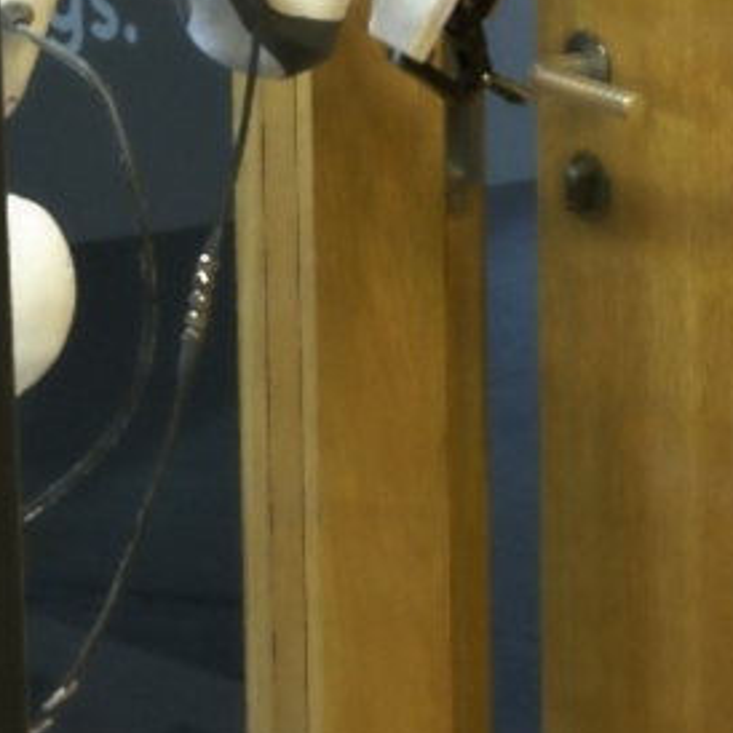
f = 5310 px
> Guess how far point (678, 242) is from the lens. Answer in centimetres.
In camera coordinates, point (678, 242) has a depth of 349 cm.
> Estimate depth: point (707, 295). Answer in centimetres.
The camera is separated from point (707, 295) by 347 cm.
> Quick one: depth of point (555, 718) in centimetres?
Point (555, 718) sits 368 cm from the camera.
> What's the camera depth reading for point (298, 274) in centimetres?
The scene depth at point (298, 274) is 349 cm.
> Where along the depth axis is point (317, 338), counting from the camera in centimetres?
The distance from the camera to point (317, 338) is 349 cm.
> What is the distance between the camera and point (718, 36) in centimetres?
Seen from the camera, point (718, 36) lies at a depth of 342 cm.
